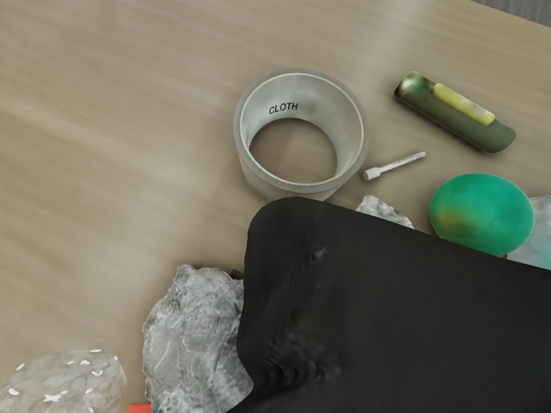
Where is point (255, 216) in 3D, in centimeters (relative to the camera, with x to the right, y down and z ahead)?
(-1.0, 0.5, 11.5)

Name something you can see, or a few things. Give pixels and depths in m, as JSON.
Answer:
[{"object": "grey tape roll", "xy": [328, 109], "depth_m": 0.168}, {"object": "green ball", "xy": [474, 219], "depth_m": 0.141}, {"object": "craft knife", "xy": [407, 89], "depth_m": 0.184}, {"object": "thin white rod", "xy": [376, 172], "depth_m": 0.180}]

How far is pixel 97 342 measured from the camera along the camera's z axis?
0.521 ft

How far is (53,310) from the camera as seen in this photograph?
0.532 feet

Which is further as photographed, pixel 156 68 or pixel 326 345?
pixel 156 68

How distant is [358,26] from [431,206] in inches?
7.27

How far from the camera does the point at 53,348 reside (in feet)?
0.516

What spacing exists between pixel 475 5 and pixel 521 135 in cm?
14.2

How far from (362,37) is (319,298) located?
0.248 m

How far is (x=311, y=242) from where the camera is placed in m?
0.081

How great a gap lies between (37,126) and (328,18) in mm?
278

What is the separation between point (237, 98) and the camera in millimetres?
199

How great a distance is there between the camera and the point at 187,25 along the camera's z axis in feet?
0.698

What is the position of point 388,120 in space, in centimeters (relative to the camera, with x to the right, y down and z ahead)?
(9.9, -7.5, 19.8)

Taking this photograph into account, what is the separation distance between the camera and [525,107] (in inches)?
8.03

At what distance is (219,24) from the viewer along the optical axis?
214mm

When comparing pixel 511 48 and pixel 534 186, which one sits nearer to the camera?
pixel 534 186

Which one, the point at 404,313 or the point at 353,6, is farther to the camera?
the point at 353,6
